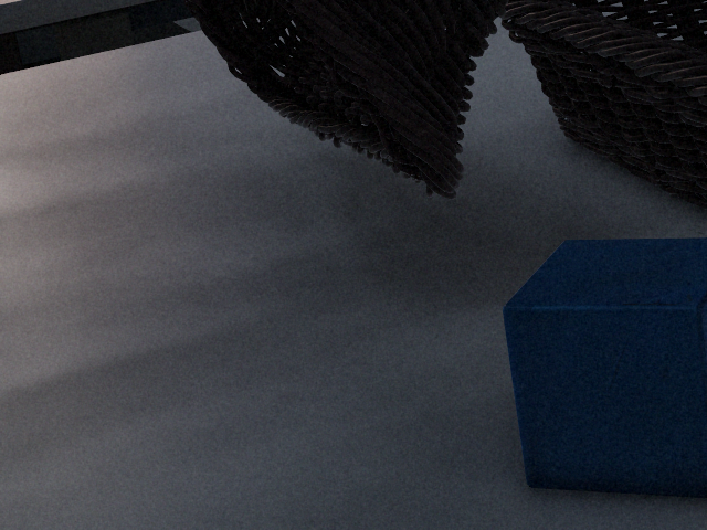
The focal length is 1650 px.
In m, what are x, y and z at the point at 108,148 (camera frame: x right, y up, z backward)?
(-0.129, 0.061, -0.870)

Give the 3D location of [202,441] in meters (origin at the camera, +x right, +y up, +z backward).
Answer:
(-0.044, -0.052, -0.484)

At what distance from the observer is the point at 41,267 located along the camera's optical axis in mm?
682

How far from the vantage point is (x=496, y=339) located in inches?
20.55

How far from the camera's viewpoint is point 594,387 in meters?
0.402

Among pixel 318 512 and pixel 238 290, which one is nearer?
pixel 318 512

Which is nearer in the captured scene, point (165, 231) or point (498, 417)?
point (498, 417)

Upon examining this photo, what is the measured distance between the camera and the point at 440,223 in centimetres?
64.8

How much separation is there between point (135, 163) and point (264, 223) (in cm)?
16.0

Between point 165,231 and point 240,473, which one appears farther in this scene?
point 165,231

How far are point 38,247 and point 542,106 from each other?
0.832ft

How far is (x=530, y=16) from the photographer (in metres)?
0.654

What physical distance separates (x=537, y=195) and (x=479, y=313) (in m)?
0.127

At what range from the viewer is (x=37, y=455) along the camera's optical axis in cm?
49.5

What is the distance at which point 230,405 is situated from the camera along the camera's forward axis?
0.507m

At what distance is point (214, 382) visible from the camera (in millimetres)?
527

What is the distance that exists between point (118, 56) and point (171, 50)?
39 millimetres

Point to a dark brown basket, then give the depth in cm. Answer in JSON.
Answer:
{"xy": [383, 41], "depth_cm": 51.3}
